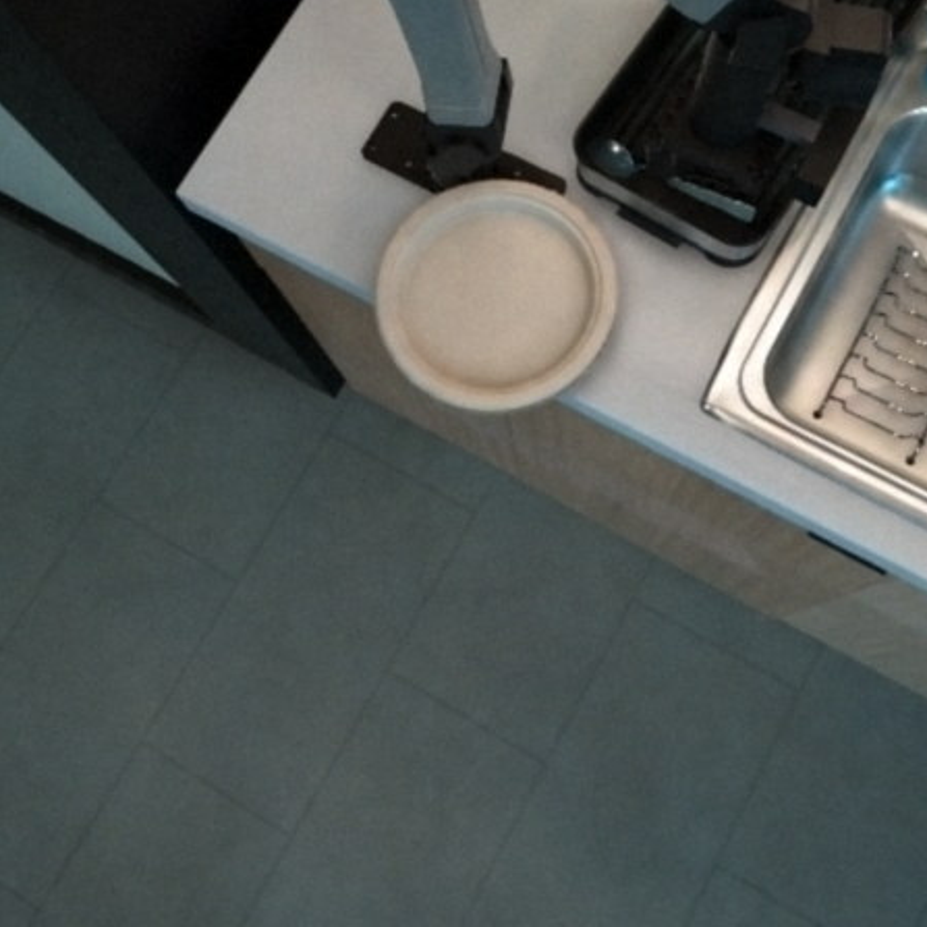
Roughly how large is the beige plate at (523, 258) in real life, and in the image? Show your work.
Actual span ≈ 22.2 cm
Edges: (373, 295), (618, 295)
Span in the image = 618 − 373 = 245 px
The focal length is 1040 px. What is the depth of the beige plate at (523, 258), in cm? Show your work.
Distance = focal length × actual span ÷ span in the image = 1040 × 22.2 ÷ 245 = 94.2 cm
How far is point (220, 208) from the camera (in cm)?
102.4
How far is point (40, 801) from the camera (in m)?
1.74
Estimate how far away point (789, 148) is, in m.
0.96
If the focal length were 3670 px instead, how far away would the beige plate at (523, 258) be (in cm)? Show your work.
Distance = focal length × actual span ÷ span in the image = 3670 × 22.2 ÷ 245 = 332.5 cm
